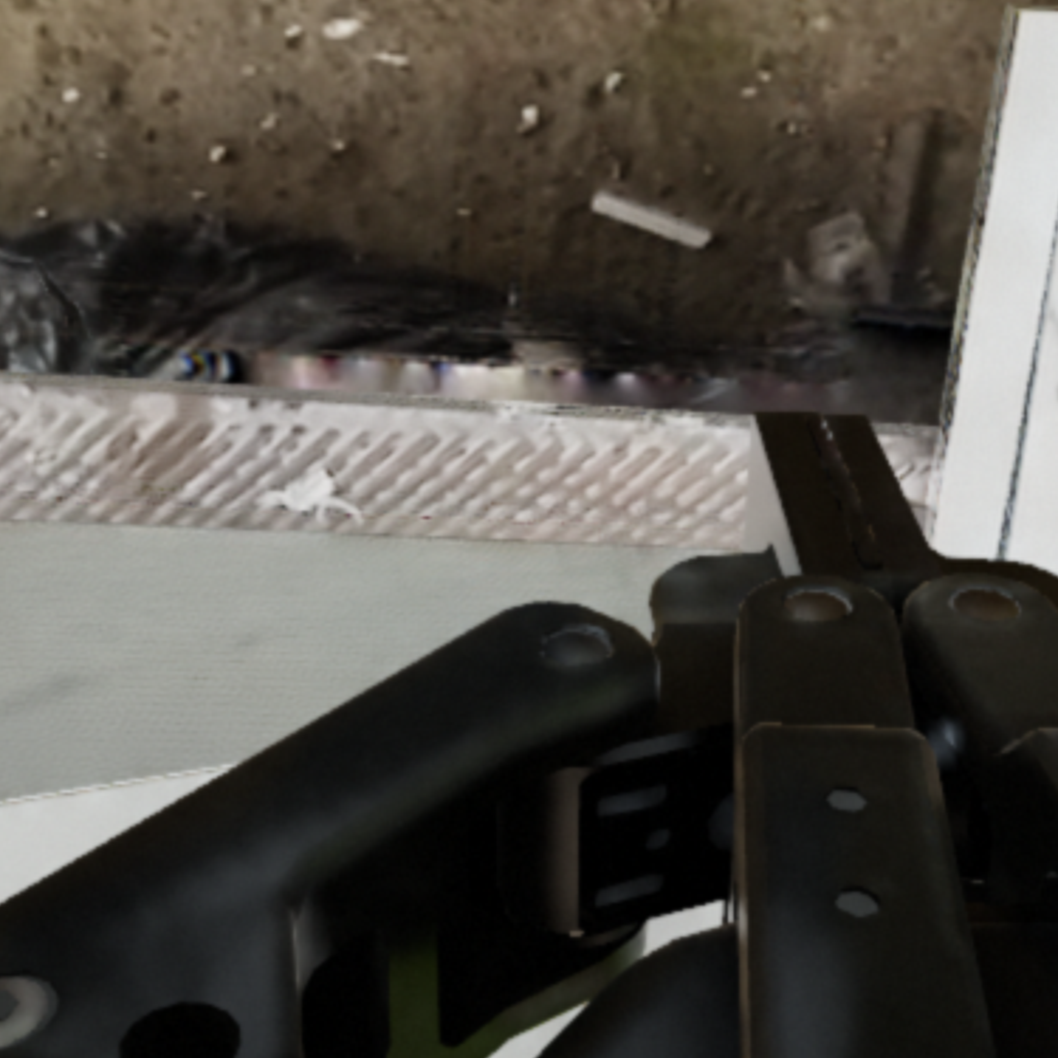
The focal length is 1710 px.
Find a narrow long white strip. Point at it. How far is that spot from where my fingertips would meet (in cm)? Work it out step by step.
Where the fingertips would meet: pixel (803, 501), depth ≈ 17.3 cm
Narrow long white strip: pixel (1000, 272), depth ≈ 45.1 cm
Ahead = object depth − fingertip depth = 45.1 − 17.3 = 27.8 cm
Right of the fingertips ≈ 9.4 cm
Down from the fingertips ≈ -4.9 cm
Total distance = √(ahead² + right² + down²) = √(27.8² + 9.4² + (-4.9)²) = 29.8 cm
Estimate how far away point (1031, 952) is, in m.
0.096
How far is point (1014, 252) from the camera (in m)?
0.450
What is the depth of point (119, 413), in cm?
47.7
